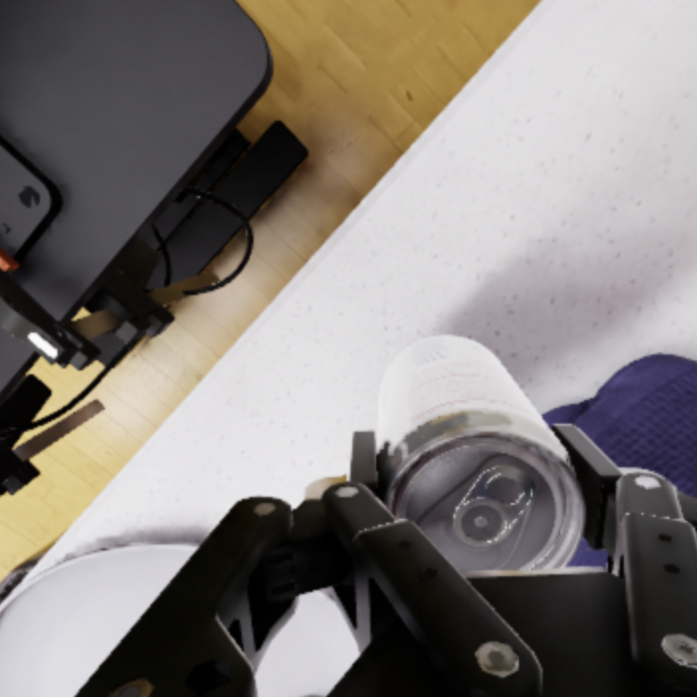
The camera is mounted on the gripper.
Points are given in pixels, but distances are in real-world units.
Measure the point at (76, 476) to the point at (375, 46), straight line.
Approximately 1151 millimeters.

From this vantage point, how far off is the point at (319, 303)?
Approximately 259 millimeters.

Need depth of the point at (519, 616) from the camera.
Approximately 78 millimeters.

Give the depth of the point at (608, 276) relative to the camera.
Approximately 250 millimeters.

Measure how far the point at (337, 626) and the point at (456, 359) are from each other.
Approximately 209 millimeters.

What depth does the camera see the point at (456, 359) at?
Approximately 178 millimeters.

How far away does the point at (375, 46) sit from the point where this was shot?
Approximately 1017 millimeters.

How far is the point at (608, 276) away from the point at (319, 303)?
Approximately 144 millimeters.

